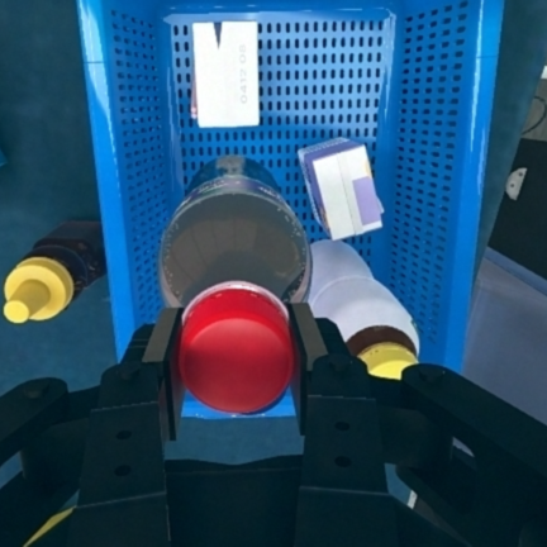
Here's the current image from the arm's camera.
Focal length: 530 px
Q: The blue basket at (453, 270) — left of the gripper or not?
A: No
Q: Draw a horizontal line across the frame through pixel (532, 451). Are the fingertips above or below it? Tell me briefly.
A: In the frame, the fingertips are above pixel (532, 451).
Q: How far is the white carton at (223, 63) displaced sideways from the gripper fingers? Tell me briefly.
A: Should be 0.7cm left.
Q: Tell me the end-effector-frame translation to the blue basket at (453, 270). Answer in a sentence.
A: Shift 16.1cm right, 5.2cm down and 22.6cm forward.
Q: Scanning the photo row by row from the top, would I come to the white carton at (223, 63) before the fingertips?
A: Yes.
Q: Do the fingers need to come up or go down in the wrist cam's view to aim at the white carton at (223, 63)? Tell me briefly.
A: Direction: up.
